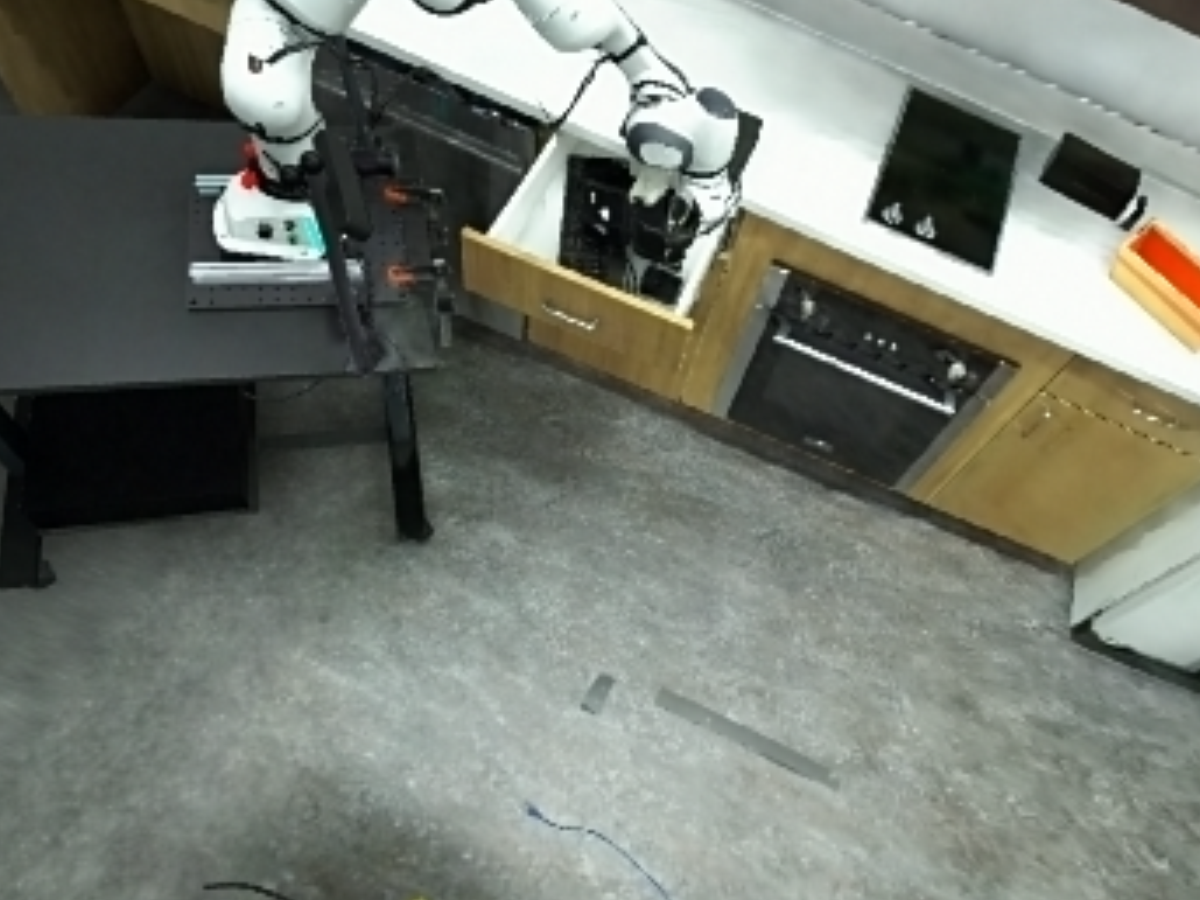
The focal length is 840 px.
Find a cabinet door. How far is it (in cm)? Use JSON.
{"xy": [1089, 460], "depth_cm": 201.3}
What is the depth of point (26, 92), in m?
2.17
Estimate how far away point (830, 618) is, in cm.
226.0
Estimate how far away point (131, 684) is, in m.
1.80
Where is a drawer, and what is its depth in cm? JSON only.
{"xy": [1103, 383], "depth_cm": 180.4}
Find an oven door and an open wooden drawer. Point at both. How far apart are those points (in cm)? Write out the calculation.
Oven door: at (802, 372), depth ≈ 204.2 cm
Open wooden drawer: at (530, 229), depth ≈ 171.1 cm
Difference across the image ≈ 64.0 cm
Depth difference = 204.2 - 171.1 = 33.1 cm
Straight-line distance = sqrt(difference across the image^2 + depth difference^2) = sqrt(64.0^2 + 33.1^2) = 72.1 cm
